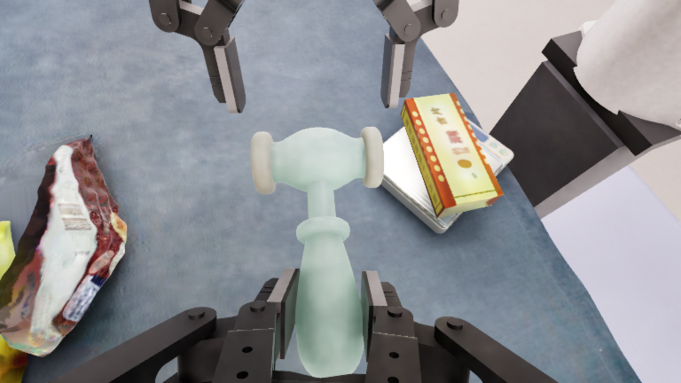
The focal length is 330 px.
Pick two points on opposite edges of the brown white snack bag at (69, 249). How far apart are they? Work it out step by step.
Real span ≈ 15.1 cm
Opposite edges: (28, 353), (100, 171)
Span in the image = √((100 − 28)² + (353 − 171)²) = 196 px
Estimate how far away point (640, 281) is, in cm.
69.1
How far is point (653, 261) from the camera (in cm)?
71.2
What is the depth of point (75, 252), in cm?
23.9
